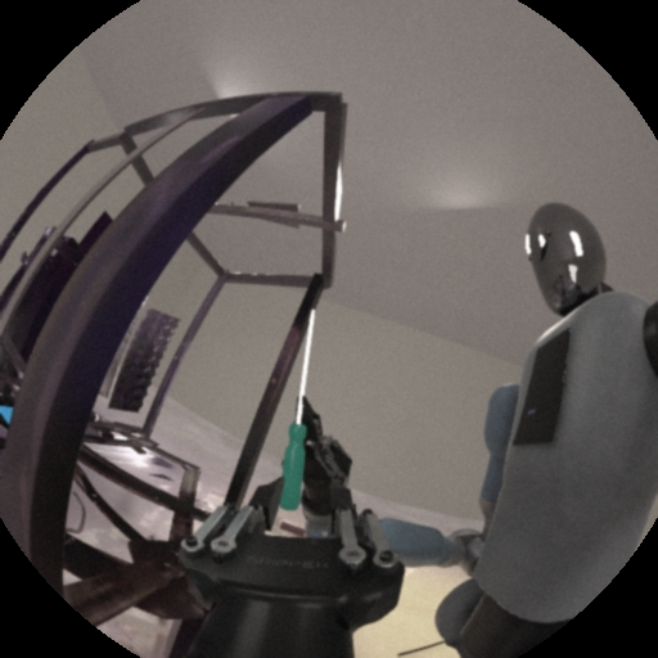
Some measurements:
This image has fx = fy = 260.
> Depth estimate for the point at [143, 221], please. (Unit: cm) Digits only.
10.7
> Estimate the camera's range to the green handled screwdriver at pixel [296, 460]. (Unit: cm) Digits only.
24.1
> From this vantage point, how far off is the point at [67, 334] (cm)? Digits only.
7.8
